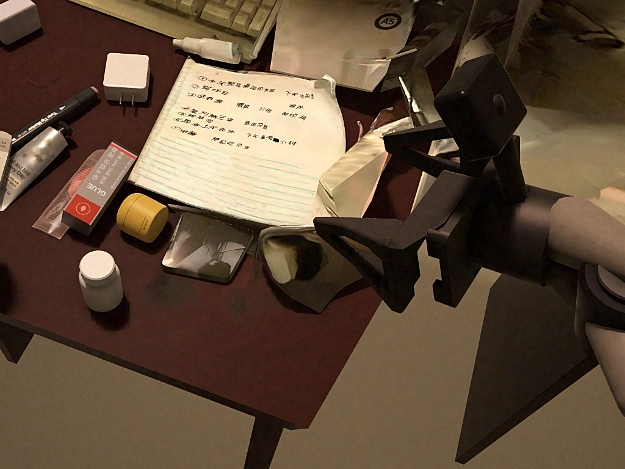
Input: Say the depth of the square white charger at (119, 83). [centimetres]
Output: 73.7
Input: Along the viewing direction, how far away is the white lined notebook at (260, 152)? [centimetres]
Output: 73.0
Input: I want to know how far the hand cream tube at (18, 167) is from the camera. [centimetres]
Output: 67.8
Input: What distance separates the spot at (116, 99) from the camera? [centimetres]
Output: 75.1
Input: Is the yellow jar at (141, 214) nearer the camera than the spot at (478, 405) is? Answer yes or no.
Output: Yes.
Input: Between the hand cream tube at (18, 167) and the yellow jar at (141, 214), how far is it? [centimetres]
Output: 13.9
Input: How far back from the lens is the spot at (234, 33)? [centimetres]
Output: 80.7
